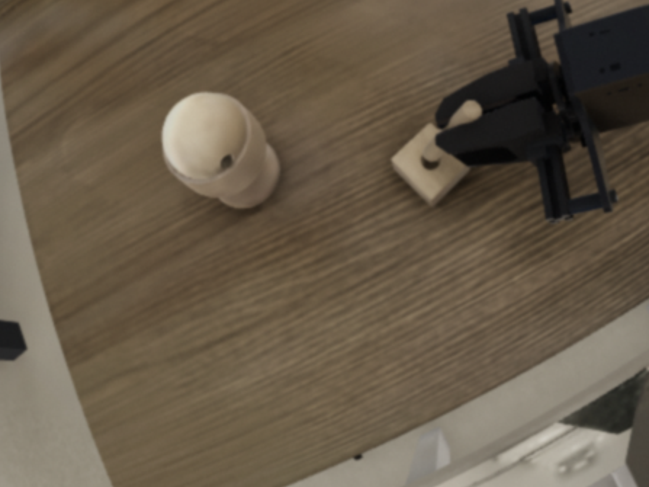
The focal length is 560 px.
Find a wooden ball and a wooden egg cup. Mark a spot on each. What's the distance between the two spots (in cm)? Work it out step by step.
Wooden ball: at (214, 135), depth ≈ 24.1 cm
Wooden egg cup: at (253, 188), depth ≈ 30.2 cm
Gap across the image ≈ 2.2 cm
Depth gap = 30.2 - 24.1 = 6.1 cm
Total distance = sqrt(gap across the image^2 + depth gap^2) = sqrt(2.2^2 + 6.1^2) = 6.5 cm
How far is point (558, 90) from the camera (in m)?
0.21
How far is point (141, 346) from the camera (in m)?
0.30
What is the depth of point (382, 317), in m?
0.28
